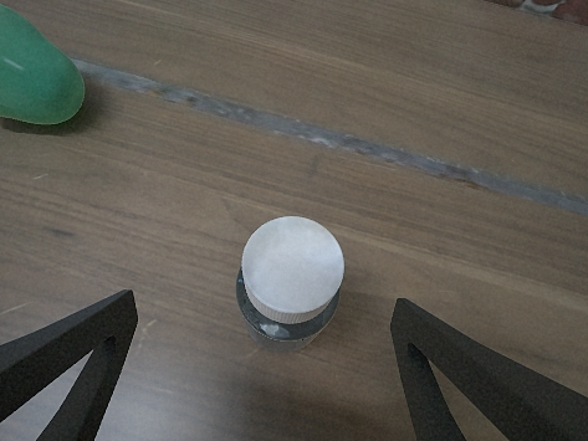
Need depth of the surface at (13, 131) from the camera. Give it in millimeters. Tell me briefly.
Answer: Roughly 232 mm from the viewpoint.
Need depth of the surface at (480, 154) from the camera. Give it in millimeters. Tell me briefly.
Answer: Roughly 256 mm from the viewpoint.
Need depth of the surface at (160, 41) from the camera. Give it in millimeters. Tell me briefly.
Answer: Roughly 291 mm from the viewpoint.
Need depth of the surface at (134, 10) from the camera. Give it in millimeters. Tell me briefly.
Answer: Roughly 309 mm from the viewpoint.
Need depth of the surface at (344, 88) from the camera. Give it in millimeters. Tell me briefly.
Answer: Roughly 280 mm from the viewpoint.
